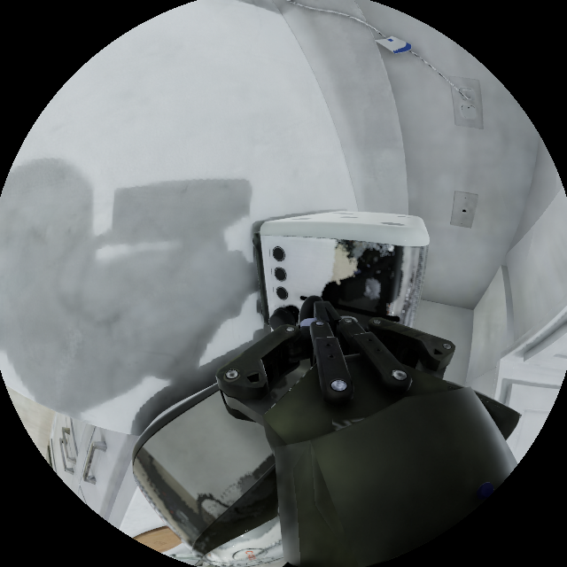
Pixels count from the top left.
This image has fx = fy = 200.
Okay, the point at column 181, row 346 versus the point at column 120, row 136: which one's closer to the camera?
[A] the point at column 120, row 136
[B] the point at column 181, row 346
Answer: [A] the point at column 120, row 136
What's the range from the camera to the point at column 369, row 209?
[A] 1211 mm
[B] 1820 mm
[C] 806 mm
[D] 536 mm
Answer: [D] 536 mm
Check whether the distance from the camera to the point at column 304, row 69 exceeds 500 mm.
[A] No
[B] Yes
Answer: [A] No
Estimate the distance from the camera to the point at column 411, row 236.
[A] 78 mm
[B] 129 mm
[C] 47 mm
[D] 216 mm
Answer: [B] 129 mm
